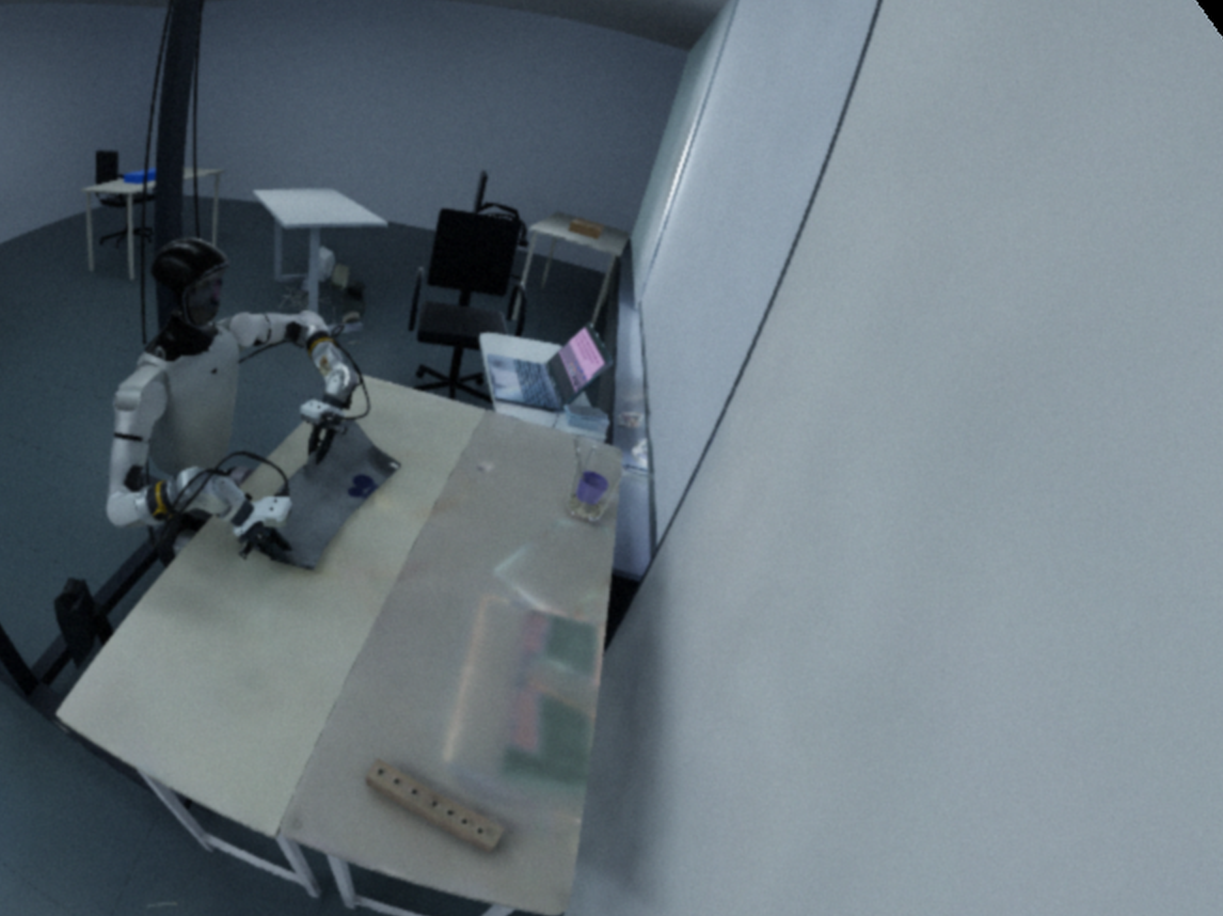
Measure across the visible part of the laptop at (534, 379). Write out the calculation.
Real size ≈ 41.7 cm
Edges: (493, 393), (609, 357)
Apparent size = √((609 − 493)² + (393 − 357)²) = 121 px
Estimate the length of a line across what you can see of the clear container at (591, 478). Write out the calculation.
Real size ≈ 15.2 cm
Edges: (572, 513), (605, 453)
Apparent size = √((605 − 572)² + (513 − 453)²) = 68 px
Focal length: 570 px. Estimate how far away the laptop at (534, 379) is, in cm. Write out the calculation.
Depth = focal length × real size ÷ apparent size = 570 × 41.7 ÷ 121 = 196.4 cm
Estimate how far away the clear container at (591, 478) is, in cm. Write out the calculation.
Depth = focal length × real size ÷ apparent size = 570 × 15.2 ÷ 68 = 127.4 cm
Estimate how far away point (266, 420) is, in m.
2.523
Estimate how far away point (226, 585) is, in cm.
86.4
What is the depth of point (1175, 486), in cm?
19.5
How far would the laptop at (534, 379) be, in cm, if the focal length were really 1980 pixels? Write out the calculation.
Depth = focal length × real size ÷ apparent size = 1980 × 41.7 ÷ 121 = 682.4 cm
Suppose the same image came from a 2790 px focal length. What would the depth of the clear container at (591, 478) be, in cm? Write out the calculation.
Depth = focal length × real size ÷ apparent size = 2790 × 15.2 ÷ 68 = 623.6 cm
